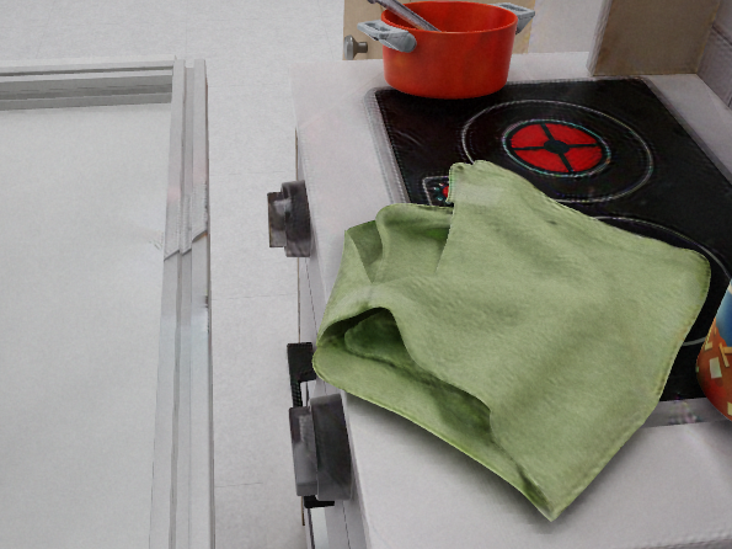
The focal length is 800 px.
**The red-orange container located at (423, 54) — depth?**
About 475 millimeters

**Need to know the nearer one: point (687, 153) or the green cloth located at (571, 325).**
The green cloth located at (571, 325)

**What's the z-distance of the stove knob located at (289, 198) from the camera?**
About 485 millimeters

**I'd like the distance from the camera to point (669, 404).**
About 326 millimeters

